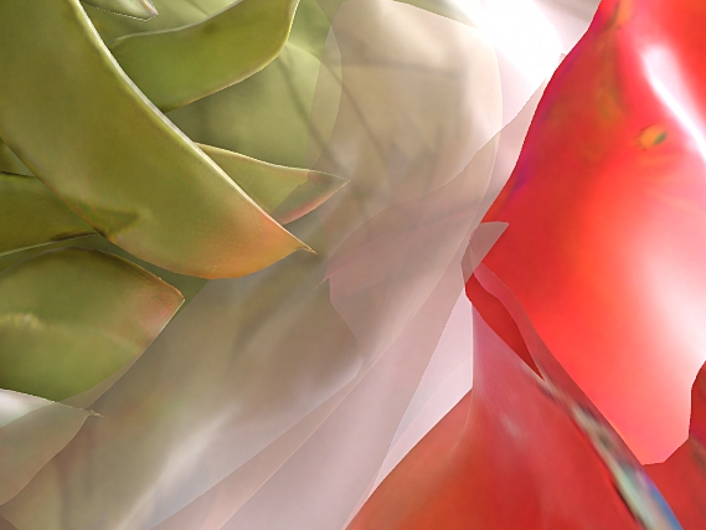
Input: Give me the range from the camera to pixel <534, 339>. Measure in inches.
Output: ~8.9 inches
Input: What's the length of the vector from pixel <163, 243> to the loose pea pod at <175, 219>? Measure in inches.
Output: ~0.2 inches
Input: Can you tell if the loose pea pod at <175, 219> is more than 24 inches away from the camera?
Output: no
Input: How far is pixel <463, 516> away from pixel <694, 353>? Measure in inches.
Output: ~2.0 inches
